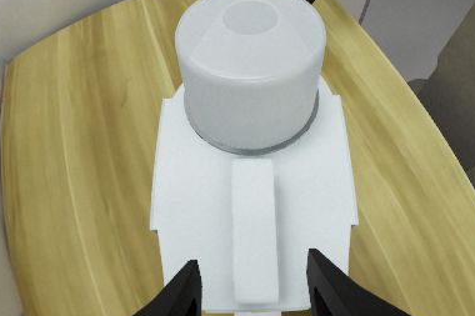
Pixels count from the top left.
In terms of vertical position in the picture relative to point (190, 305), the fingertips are further up.
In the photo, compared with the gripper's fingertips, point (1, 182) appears higher.
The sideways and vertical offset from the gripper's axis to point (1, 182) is 14.4 in left and 2.9 in down.
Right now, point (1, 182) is 16.9 in from the gripper tips.
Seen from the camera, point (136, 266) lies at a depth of 11.3 in.
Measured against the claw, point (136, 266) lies left.
